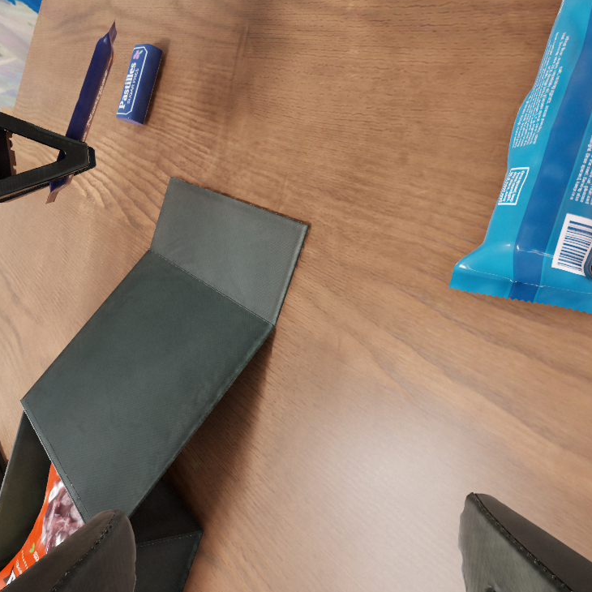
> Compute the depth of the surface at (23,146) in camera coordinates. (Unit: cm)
85cm
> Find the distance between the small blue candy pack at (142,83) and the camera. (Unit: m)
0.52m
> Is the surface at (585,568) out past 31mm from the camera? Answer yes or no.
Yes
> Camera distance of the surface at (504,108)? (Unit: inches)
10in
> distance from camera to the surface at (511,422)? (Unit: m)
0.23m
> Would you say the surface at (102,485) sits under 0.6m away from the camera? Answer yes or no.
Yes
